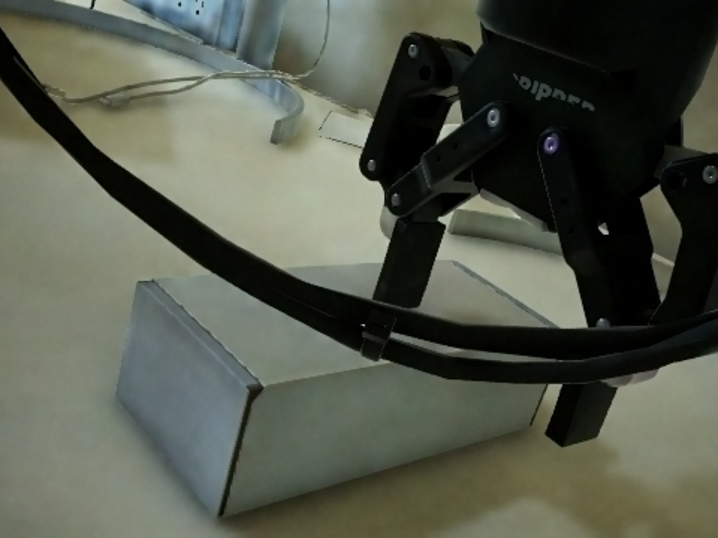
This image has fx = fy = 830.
What's the depth to the cable located at (56, 91)? Tell me briefly.

626 mm from the camera.

Next: the spot at (23, 507) or the spot at (328, 44), which is closer to the camera? Tell me briefly.

Going with the spot at (23, 507).

Please tell me the depth of the spot at (401, 33) as seen from the camera. Tell me briefly.

937 mm or so.

Where along the depth axis is the spot at (108, 232), counting from the camera? Tell me briefly.

Somewhere near 463 mm.

the camera and the spot at (178, 14) less than 3000 mm apart?

Yes.

I need to know: is the spot at (367, 422) over 600 mm from the camera?

No.

How far away from the viewer does the spot at (428, 423) sit? Tell me briefly.

It's 328 mm away.

